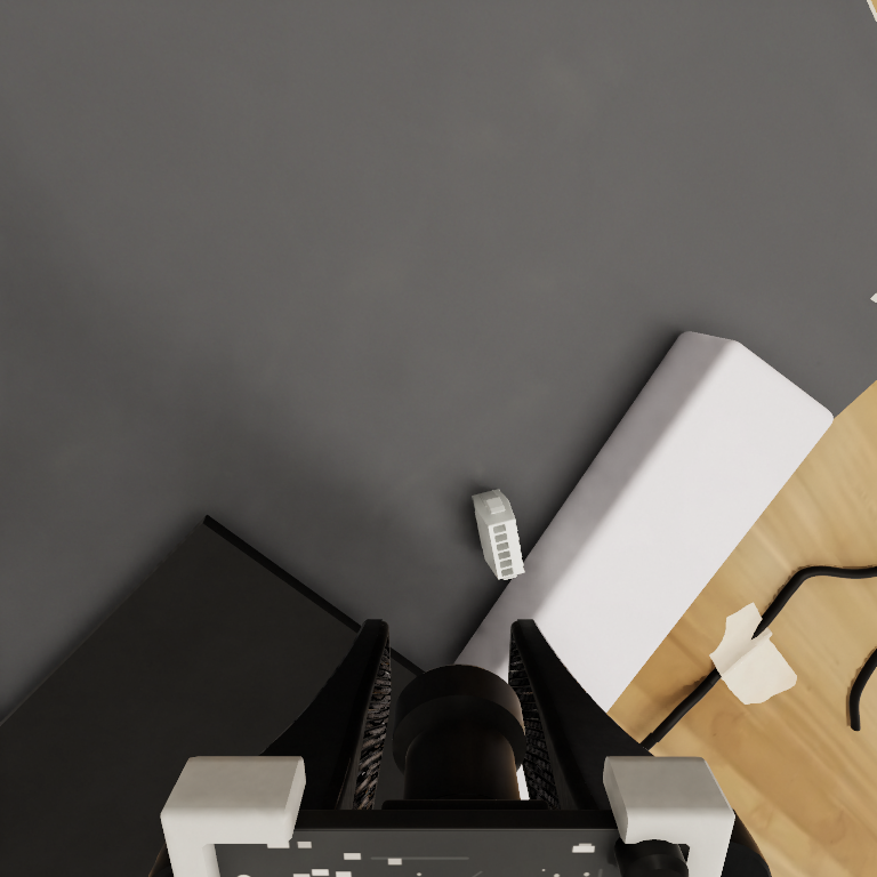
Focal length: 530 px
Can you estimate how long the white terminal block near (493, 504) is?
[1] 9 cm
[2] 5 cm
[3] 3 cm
3
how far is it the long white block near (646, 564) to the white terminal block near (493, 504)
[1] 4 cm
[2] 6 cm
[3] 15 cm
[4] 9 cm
2
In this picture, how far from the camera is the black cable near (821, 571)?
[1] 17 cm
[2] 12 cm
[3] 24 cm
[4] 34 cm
3
